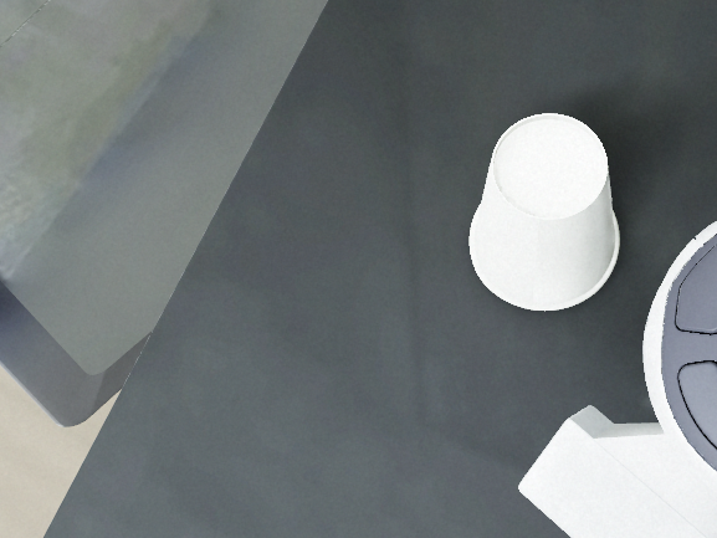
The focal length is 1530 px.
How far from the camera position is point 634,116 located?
0.903m

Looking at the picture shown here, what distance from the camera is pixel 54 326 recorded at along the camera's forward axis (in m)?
1.145

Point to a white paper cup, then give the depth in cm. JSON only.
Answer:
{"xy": [544, 175], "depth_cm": 78.6}

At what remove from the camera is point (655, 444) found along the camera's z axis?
1.703 ft

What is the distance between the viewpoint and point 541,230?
78.4 centimetres

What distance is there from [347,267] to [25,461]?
2.790ft

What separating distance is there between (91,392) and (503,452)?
0.471 metres

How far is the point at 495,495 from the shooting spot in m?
0.834

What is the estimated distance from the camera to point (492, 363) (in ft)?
2.819

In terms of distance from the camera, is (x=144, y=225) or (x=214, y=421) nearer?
(x=214, y=421)

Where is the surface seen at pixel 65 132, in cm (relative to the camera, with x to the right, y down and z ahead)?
(-19.9, -9.3, 104.7)

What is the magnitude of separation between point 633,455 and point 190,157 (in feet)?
2.184

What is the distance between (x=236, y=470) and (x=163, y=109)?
33.5cm

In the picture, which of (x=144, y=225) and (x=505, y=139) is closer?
(x=505, y=139)

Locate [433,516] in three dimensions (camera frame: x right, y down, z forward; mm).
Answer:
(40, 134, 833)

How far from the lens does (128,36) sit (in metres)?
1.033

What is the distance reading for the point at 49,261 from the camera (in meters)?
1.105

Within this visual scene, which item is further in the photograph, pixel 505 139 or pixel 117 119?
pixel 117 119
